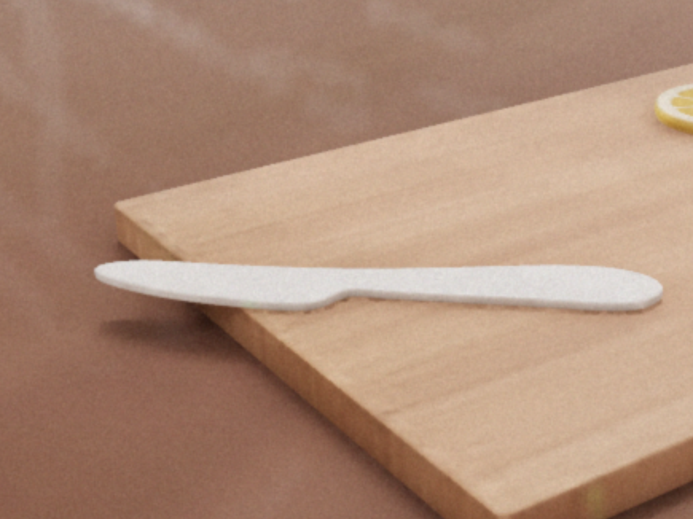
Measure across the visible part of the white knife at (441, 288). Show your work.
True size ≈ 17.1 cm
Endpoints: (111, 285), (662, 291)
Size in pixels = √((662 - 111)² + (291 - 285)²) = 551 px
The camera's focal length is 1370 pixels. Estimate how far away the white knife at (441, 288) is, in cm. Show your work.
Depth = focal length · true size / size in pixels = 1370 · 17.1 / 551 = 42.5 cm
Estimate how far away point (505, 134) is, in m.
0.56
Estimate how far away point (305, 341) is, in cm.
40.0
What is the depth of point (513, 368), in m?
0.38
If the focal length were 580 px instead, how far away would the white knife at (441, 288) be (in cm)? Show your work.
Depth = focal length · true size / size in pixels = 580 · 17.1 / 551 = 18.0 cm
